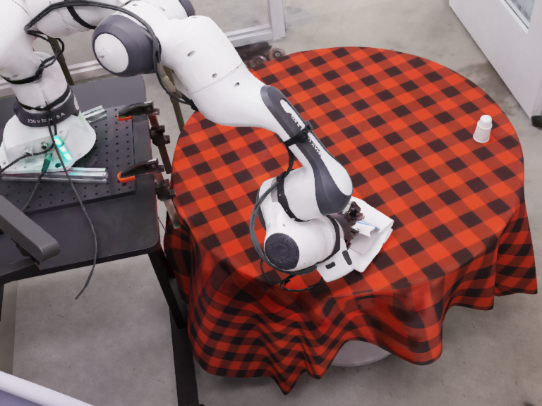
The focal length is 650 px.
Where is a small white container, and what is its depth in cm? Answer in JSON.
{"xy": [483, 133], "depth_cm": 167.2}
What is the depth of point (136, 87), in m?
1.719
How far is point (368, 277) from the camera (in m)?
1.455
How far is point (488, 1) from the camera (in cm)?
292.1
